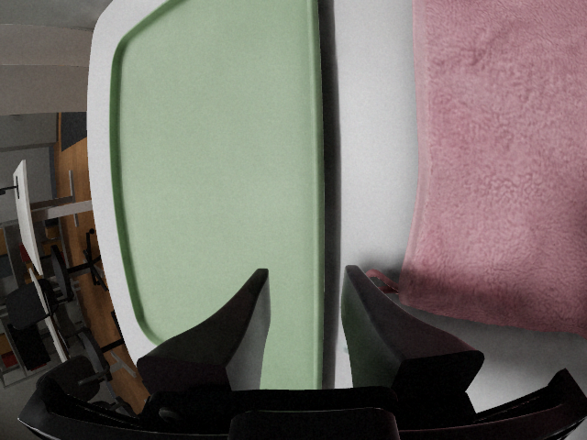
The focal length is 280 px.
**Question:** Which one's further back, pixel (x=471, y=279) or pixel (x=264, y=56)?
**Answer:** Pixel (x=264, y=56).

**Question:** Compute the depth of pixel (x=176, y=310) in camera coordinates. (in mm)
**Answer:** 269 millimeters.

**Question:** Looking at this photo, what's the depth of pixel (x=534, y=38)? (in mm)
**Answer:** 76 millimeters.

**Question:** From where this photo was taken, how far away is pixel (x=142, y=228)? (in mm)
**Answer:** 274 millimeters.

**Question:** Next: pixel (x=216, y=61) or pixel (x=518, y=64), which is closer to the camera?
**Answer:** Pixel (x=518, y=64).

